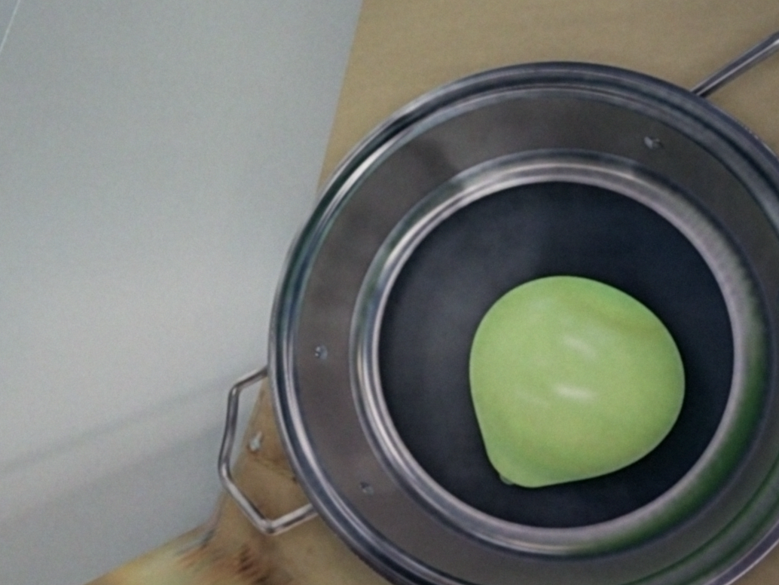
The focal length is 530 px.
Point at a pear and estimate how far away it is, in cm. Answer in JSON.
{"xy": [563, 372], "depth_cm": 8.0}
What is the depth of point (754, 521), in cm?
6.9
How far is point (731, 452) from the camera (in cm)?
9.2
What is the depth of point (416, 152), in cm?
12.3
